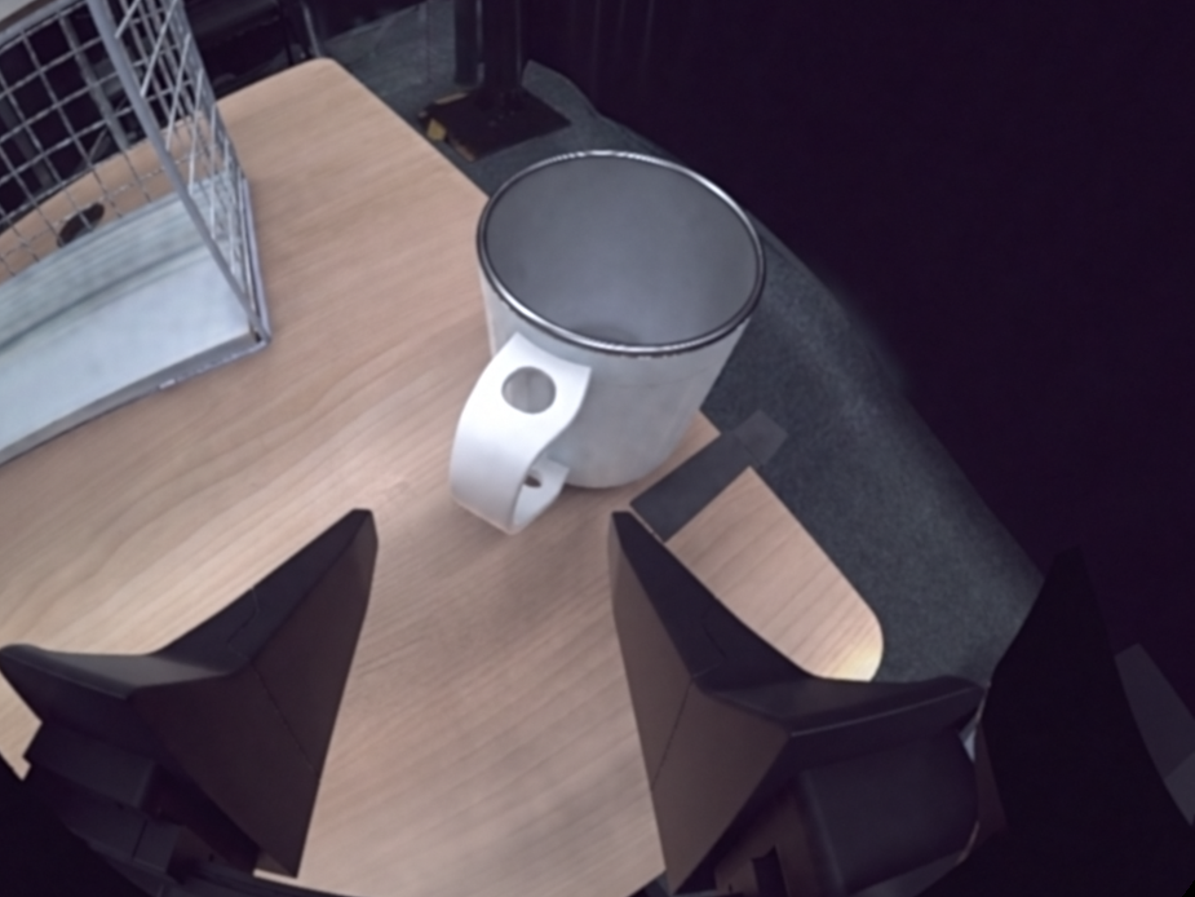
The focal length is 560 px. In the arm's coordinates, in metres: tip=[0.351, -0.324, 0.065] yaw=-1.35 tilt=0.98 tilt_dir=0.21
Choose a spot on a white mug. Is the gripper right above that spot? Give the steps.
White mug: pixel (650, 300)
Where the gripper would land: (506, 604)
Gap right in the picture ≈ 0.058 m
Gap up in the picture ≈ 0.114 m
Picture right, in the arm's axes = (cos(yaw), sin(yaw)) = (cos(-1.35), sin(-1.35)) = (0.219, -0.976)
Picture up, in the arm's axes = (-sin(yaw), cos(yaw)) = (0.976, 0.219)
Move = gap right × picture right + gap up × picture up = 0.058 × (0.219, -0.976) + 0.114 × (0.976, 0.219) = (0.124, -0.032) m
Goal = tip + move = (0.351, -0.324) + (0.124, -0.032) = (0.475, -0.356) m
Length of the move = √(0.124² + (-0.032)²) = 0.128 m
Lined up (within 0.02 m)? 0.128 ≥ 0.02, so no
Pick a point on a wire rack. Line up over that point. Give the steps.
Wire rack: pixel (120, 286)
Where the gripper would land: (506, 604)
Gap right in the picture ≈ -0.231 m
Gap up in the picture ≈ 0.155 m
Picture right, in the arm's axes = (cos(yaw), sin(yaw)) = (cos(-1.35), sin(-1.35)) = (0.219, -0.976)
Picture up, in the arm's axes = (-sin(yaw), cos(yaw)) = (0.976, 0.219)
Move = gap right × picture right + gap up × picture up = -0.231 × (0.219, -0.976) + 0.155 × (0.976, 0.219) = (0.101, 0.259) m
Goal = tip + move = (0.351, -0.324) + (0.101, 0.259) = (0.452, -0.065) m
Length of the move = √(0.101² + 0.259²) = 0.278 m
Lined up to begin with (within 0.02 m)? 0.278 ≥ 0.02, so no
